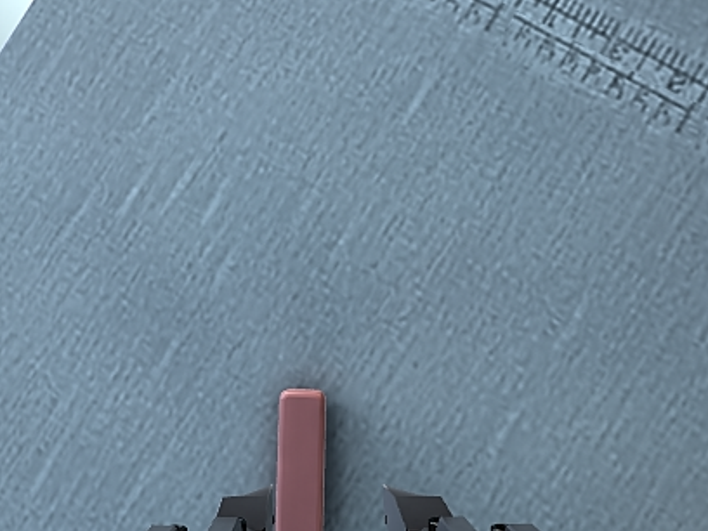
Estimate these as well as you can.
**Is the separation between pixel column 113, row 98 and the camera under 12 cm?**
No.

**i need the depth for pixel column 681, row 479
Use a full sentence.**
Measured from the camera, pixel column 681, row 479 is 0.266 m away.

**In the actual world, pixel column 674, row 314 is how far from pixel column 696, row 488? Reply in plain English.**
Straight-line distance, pixel column 674, row 314 to pixel column 696, row 488: 0.061 m.

